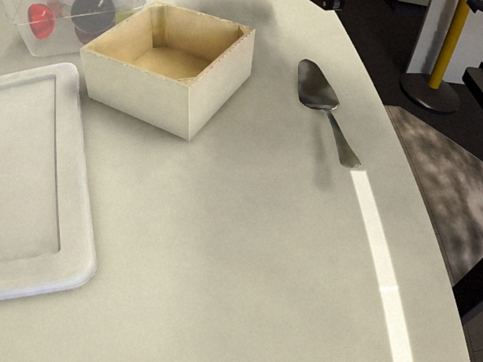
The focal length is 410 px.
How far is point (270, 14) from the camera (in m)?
0.56
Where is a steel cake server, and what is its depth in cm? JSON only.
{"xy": [311, 92], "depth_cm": 43.6}
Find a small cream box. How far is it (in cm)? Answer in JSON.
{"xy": [171, 51], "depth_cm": 48.5}
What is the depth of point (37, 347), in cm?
25.8
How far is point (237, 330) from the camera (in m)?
0.27
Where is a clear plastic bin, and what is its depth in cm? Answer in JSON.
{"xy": [82, 9], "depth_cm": 43.8}
